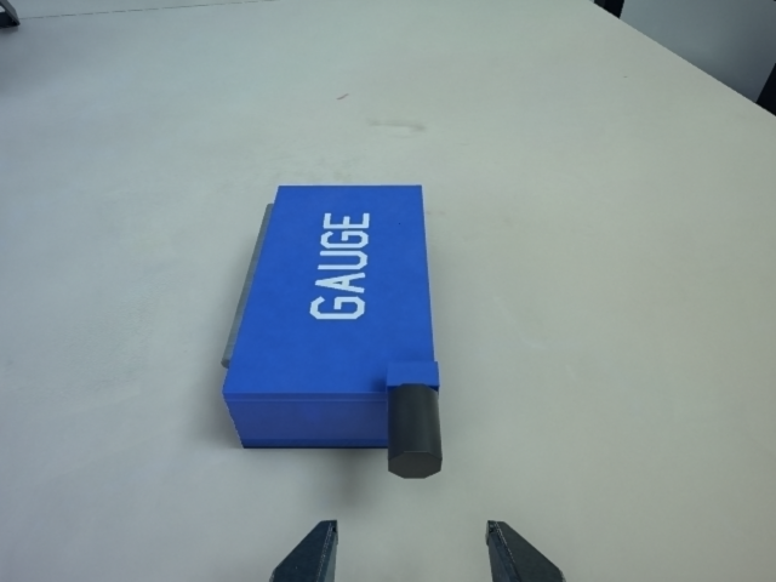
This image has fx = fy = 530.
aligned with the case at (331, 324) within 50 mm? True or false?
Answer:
True
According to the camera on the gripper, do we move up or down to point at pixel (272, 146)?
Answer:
To face pixel (272, 146) head-on, the arm should shift in its camera frame up.
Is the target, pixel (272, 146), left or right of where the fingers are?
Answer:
The side of the gripper that pixel (272, 146) is on is the left.
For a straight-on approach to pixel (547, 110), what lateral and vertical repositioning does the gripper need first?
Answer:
In the plane normal to the approach direction, the tool must move to align with pixel (547, 110) by 96 mm to the right and 54 mm up.
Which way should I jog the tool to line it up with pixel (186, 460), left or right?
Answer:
To line up with pixel (186, 460), the gripper must shift left.
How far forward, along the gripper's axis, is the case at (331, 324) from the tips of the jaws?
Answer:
The forward offset of the case at (331, 324) from the gripper's fingertips along the gripper's axis is 66 mm.
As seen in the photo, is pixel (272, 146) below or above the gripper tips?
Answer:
In the photo, pixel (272, 146) is above the gripper tips.
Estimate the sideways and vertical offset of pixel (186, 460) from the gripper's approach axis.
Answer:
The in-plane displacement from the gripper axis to pixel (186, 460) amounts to 69 mm to the left and 27 mm down.
